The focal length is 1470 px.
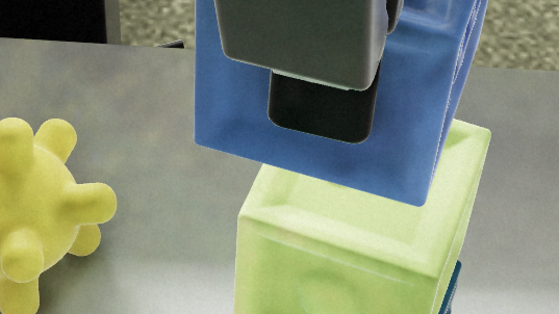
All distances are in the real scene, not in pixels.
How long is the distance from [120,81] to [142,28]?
88.7cm

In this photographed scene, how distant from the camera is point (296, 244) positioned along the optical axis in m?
0.377

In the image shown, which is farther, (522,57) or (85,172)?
(522,57)

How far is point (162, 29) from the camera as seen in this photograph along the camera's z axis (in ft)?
4.902

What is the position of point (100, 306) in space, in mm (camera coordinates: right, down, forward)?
(-67, 56, 546)

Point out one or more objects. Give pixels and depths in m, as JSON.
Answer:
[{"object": "yellow toy", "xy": [3, 183], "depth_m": 0.511}]

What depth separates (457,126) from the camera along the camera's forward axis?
40.0 cm

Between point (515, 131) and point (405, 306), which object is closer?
point (405, 306)

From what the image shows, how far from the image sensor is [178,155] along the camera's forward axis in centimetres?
59.2

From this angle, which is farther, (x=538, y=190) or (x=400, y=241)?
(x=538, y=190)

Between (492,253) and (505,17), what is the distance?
0.988m

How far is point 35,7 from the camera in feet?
2.600

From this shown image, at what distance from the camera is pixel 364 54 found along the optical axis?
24.4 cm

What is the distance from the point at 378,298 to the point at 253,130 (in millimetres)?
85

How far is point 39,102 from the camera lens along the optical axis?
606mm

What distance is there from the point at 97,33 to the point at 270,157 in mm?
499

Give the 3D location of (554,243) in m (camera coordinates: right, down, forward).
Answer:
(0.107, 0.034, 0.575)

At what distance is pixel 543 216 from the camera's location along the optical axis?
58.2 cm
